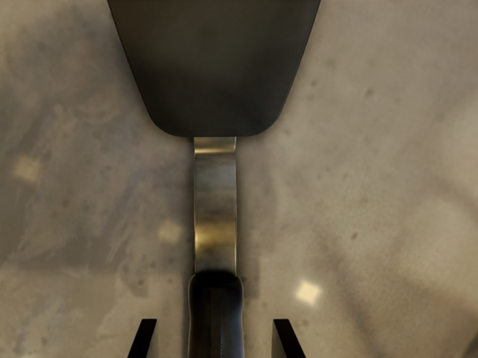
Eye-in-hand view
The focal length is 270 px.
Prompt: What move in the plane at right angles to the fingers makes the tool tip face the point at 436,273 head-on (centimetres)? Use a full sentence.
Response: The move is 11.9 centimeters to the right and 2.1 centimeters up.

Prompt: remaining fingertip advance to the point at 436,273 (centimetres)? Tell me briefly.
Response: 1.8 centimeters ahead.

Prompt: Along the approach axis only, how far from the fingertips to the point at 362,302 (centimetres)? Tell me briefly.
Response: Close to 1.9 centimeters.

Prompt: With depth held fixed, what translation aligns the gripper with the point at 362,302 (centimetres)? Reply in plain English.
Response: 8.1 centimeters to the right and 0.4 centimeters up in the gripper's frame.

